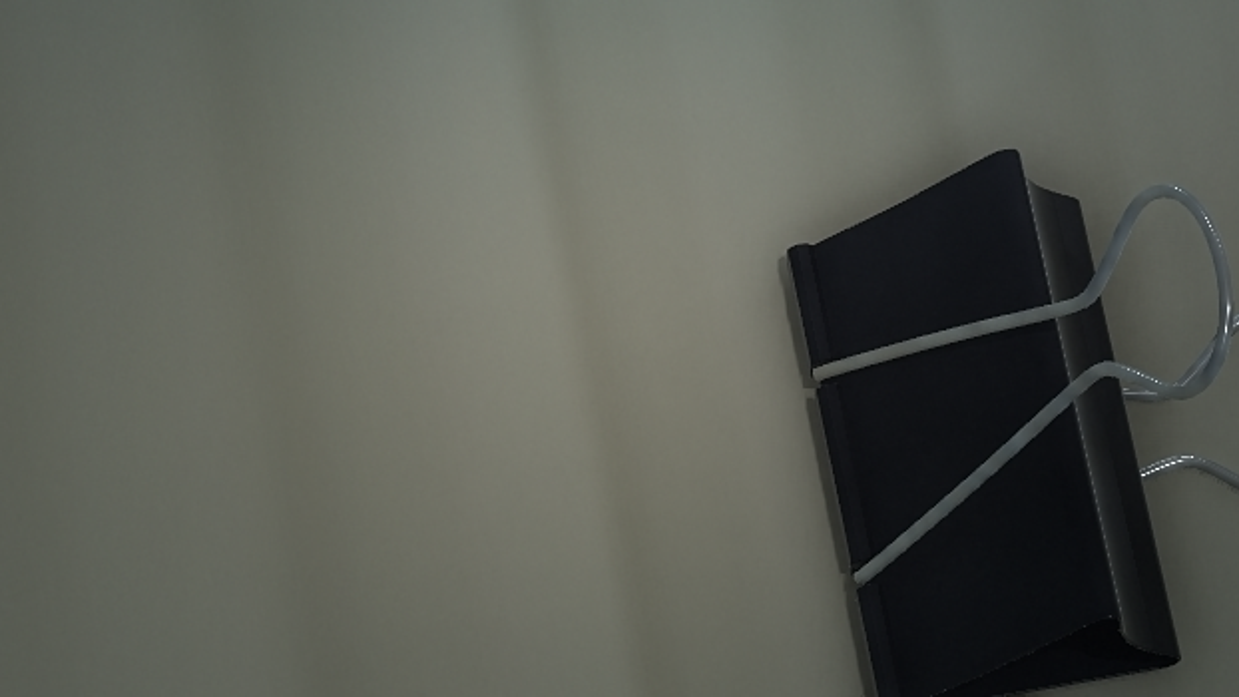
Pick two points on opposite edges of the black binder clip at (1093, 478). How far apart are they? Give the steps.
Actual size ≈ 5.0 cm
Edges: (1034, 183), (1133, 672)
Apparent size = √((1133 − 1034)² + (672 − 183)²) = 499 px
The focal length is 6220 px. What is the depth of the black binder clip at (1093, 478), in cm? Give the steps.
Depth = focal length × actual size / apparent size = 6220 × 5.0 / 499 = 62.3 cm
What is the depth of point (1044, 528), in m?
0.600
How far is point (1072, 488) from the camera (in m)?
0.599
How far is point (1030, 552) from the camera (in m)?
0.601
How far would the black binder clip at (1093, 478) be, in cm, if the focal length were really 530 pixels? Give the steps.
Depth = focal length × actual size / apparent size = 530 × 5.0 / 499 = 5.3 cm
